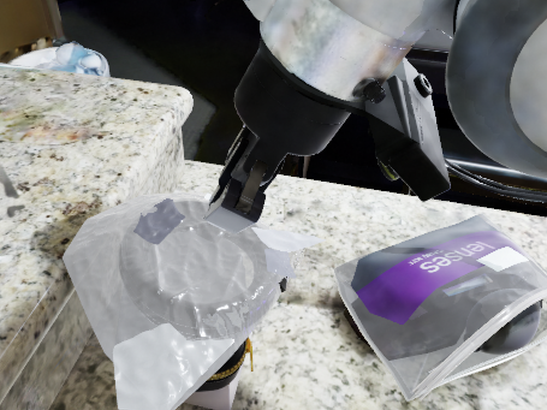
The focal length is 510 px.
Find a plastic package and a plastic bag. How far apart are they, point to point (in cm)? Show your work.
Plastic package: at (485, 279), depth ≈ 45.8 cm
Plastic bag: at (215, 293), depth ≈ 36.0 cm
Difference in the image plane ≈ 23.1 cm
Depth difference = 45.8 − 36.0 = 9.8 cm
Distance = √(difference in the image plane² + depth difference²) = √(23.1² + 9.8²) = 25.1 cm
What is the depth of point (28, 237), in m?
0.43
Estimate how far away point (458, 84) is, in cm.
21.0
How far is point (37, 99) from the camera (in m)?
0.61
